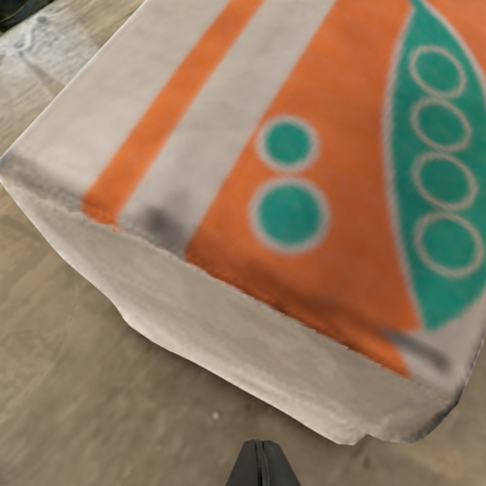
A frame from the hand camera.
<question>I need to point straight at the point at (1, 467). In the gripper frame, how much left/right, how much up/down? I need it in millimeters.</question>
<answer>left by 83 and down by 45</answer>
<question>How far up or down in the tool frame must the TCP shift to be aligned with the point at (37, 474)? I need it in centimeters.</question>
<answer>down by 5</answer>
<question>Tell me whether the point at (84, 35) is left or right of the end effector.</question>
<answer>left</answer>
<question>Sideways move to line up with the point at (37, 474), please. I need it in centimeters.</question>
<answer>left by 7</answer>
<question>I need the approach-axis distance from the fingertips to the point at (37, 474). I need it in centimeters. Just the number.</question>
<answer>4</answer>
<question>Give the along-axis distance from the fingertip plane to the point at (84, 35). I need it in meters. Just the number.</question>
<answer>0.19</answer>
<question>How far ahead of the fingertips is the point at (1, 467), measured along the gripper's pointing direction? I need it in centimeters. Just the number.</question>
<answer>5</answer>
